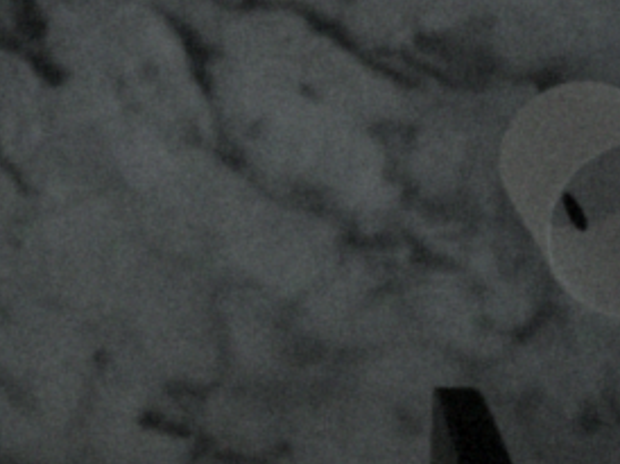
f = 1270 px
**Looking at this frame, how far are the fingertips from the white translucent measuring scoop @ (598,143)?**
15.2 centimeters

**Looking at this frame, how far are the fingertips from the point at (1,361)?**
18.8 centimeters

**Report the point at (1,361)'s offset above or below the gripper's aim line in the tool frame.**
down by 7.8 centimeters

